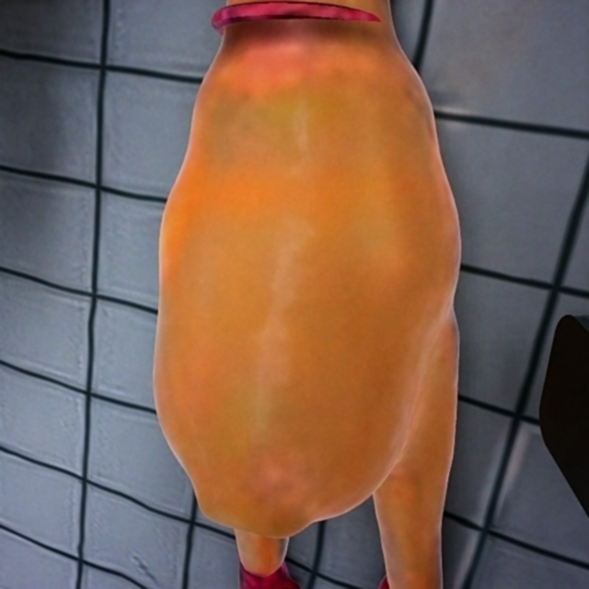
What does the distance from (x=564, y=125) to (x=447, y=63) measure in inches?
1.26

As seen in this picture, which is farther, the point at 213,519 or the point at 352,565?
the point at 352,565

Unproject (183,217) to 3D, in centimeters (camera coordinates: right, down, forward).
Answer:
(-2.3, -1.6, 12.4)

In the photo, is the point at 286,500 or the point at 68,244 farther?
the point at 68,244

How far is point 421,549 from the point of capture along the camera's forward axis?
16.4 centimetres

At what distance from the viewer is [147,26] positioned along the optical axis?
0.170 meters

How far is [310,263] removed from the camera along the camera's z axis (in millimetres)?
112

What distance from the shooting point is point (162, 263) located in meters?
0.132

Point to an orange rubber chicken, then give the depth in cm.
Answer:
(279, 434), 11.3 cm

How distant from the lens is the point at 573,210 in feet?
0.472

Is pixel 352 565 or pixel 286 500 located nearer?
pixel 286 500

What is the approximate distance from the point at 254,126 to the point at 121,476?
155 millimetres

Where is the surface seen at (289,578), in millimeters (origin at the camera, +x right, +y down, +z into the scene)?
(-2, 97, 202)

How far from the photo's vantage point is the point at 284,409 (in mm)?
113

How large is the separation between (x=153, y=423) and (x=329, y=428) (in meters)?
0.112

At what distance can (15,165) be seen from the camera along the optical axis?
0.200 m

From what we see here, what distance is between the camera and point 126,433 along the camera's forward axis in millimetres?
214

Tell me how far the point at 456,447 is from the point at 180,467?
0.096 m
